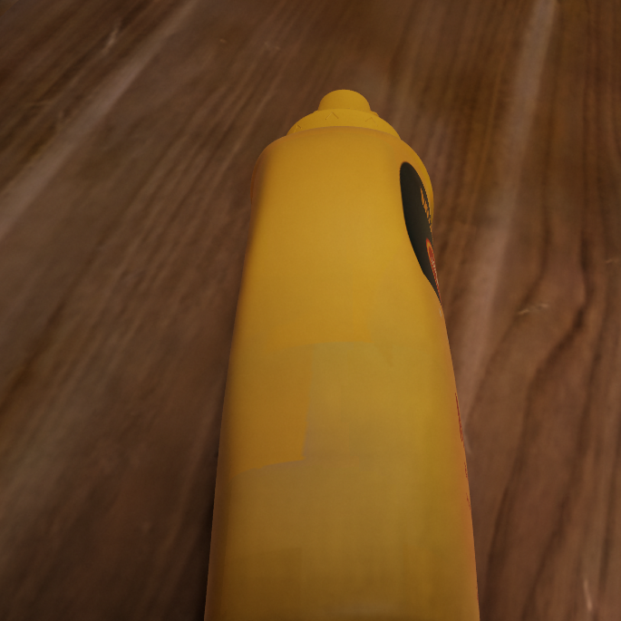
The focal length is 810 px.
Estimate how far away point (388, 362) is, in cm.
16.5
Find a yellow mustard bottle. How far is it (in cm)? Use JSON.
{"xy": [291, 574], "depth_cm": 12.7}
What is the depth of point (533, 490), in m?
0.249
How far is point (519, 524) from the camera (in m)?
0.241
